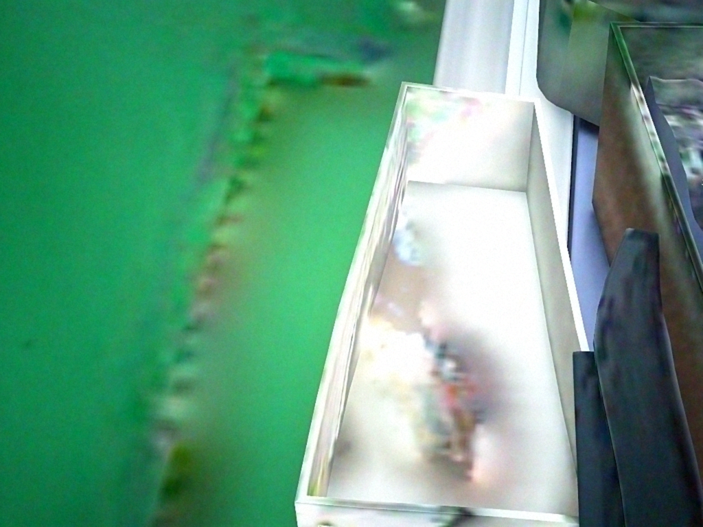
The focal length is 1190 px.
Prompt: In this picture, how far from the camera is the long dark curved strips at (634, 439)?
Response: Depth: 24.9 cm.

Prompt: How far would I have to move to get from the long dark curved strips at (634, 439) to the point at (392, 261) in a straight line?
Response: That's roughly 14.5 cm.

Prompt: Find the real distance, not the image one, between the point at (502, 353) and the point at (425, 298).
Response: Just about 3.1 cm.

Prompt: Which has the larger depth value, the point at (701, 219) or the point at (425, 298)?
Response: The point at (425, 298) is more distant.

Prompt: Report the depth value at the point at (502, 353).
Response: It's about 35.6 cm away.

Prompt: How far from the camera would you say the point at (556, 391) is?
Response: I'd say 34.6 cm.

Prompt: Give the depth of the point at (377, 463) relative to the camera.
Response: Approximately 33.4 cm.

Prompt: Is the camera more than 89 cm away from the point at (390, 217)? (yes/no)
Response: no

